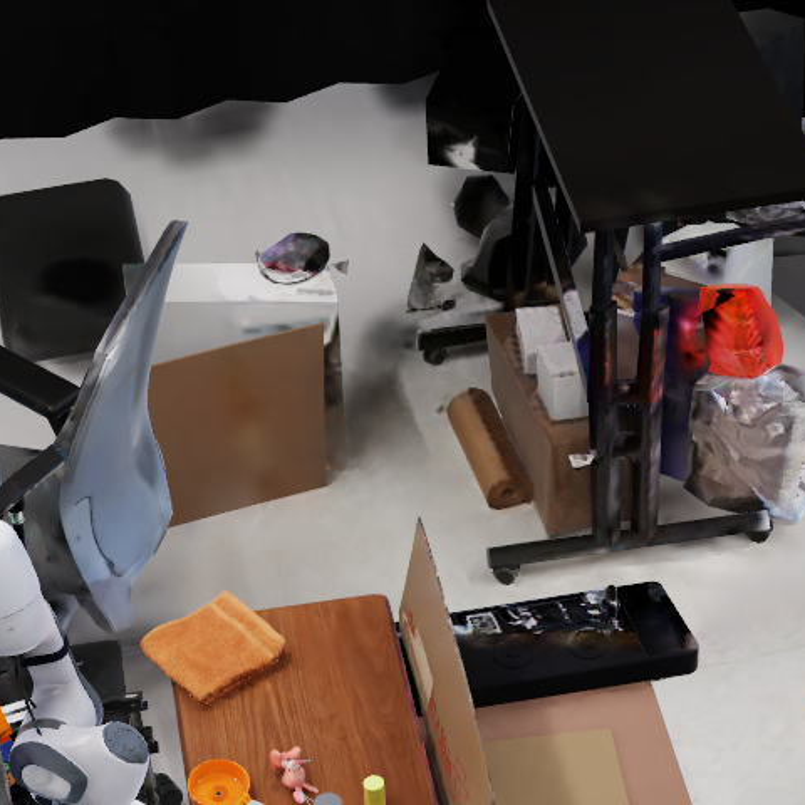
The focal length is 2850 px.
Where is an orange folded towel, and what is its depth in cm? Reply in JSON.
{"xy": [181, 649], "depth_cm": 434.5}
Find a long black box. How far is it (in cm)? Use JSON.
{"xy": [639, 644], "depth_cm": 442.6}
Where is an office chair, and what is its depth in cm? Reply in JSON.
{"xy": [103, 433], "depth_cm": 467.4}
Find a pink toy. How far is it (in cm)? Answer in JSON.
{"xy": [285, 768], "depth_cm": 413.1}
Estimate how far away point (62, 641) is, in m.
3.833
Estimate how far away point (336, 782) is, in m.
4.140
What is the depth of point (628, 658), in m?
4.404
